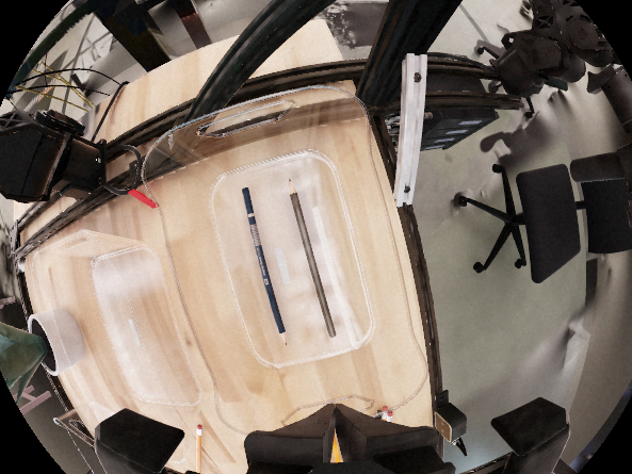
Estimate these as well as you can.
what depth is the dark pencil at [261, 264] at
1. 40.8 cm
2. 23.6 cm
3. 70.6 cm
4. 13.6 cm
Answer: 2.
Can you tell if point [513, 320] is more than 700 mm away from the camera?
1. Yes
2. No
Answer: 1.
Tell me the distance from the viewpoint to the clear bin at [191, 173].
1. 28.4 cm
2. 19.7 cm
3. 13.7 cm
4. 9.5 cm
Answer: 2.
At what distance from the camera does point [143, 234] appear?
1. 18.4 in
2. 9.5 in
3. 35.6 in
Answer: 2.
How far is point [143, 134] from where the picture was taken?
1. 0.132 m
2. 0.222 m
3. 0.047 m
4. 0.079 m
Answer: 2.
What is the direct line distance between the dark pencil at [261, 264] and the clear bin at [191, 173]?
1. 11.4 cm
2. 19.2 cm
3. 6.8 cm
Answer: 1.
